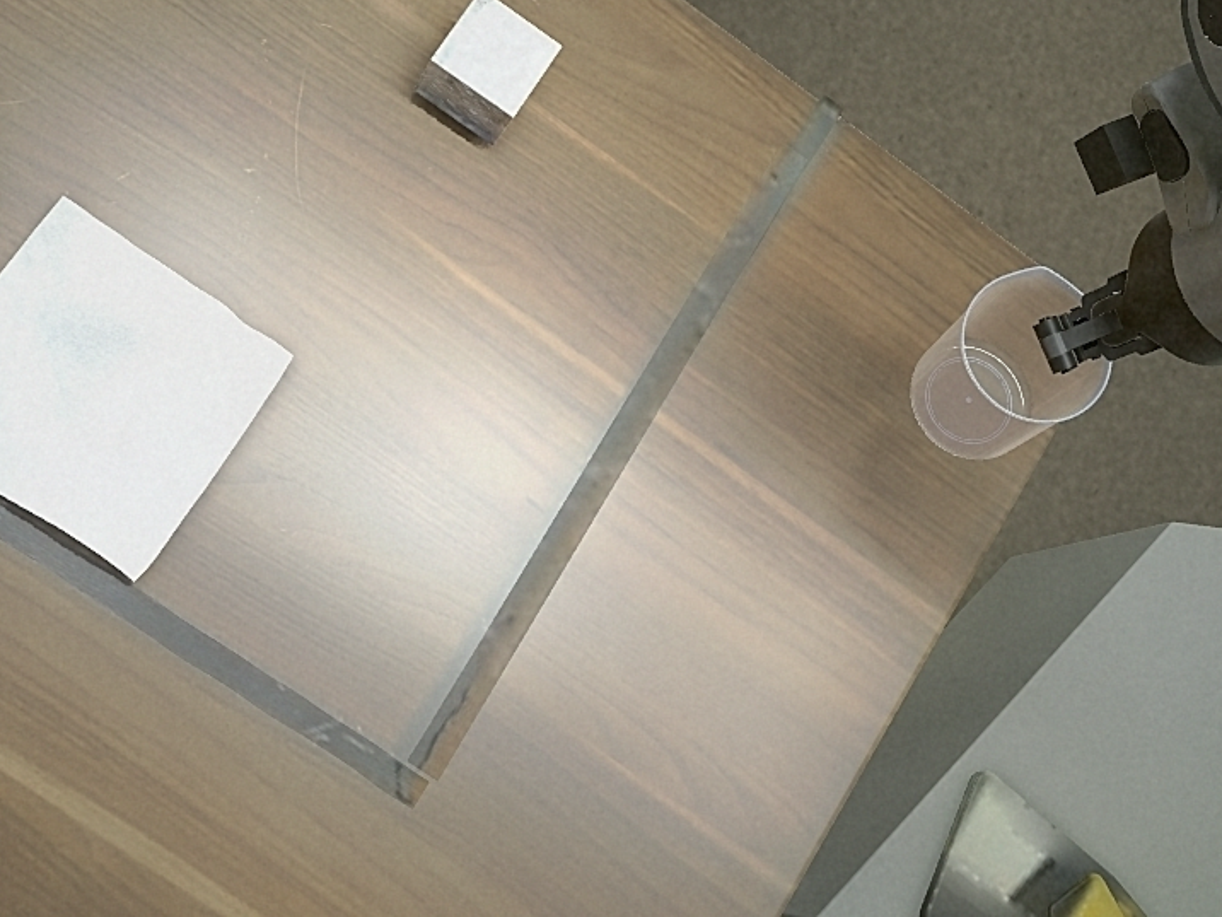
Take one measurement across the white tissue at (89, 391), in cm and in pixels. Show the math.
Actual size: about 14.6 cm
Edge pixels: (15, 501), (172, 270)
Apparent size = sqrt((172 - 15)^2 + (501 - 270)^2) = 279 px
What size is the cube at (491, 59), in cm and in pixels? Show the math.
Actual size: about 7.0 cm
Edge pixels: (452, 116), (522, 17)
Apparent size = sqrt((522 - 452)^2 + (116 - 17)^2) = 121 px
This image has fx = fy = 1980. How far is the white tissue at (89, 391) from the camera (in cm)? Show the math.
Distance = focal length * actual size / apparent size = 1980 * 14.6 / 279 = 103.6 cm
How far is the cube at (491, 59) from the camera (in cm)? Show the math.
Distance = focal length * actual size / apparent size = 1980 * 7.0 / 121 = 114.5 cm
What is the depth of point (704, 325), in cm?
112.5
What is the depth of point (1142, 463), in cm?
217.9
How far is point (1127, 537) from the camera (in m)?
1.87
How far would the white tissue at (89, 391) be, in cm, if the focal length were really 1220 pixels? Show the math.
Distance = focal length * actual size / apparent size = 1220 * 14.6 / 279 = 63.8 cm
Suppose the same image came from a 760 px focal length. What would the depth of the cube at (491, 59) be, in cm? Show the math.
Distance = focal length * actual size / apparent size = 760 * 7.0 / 121 = 44.0 cm
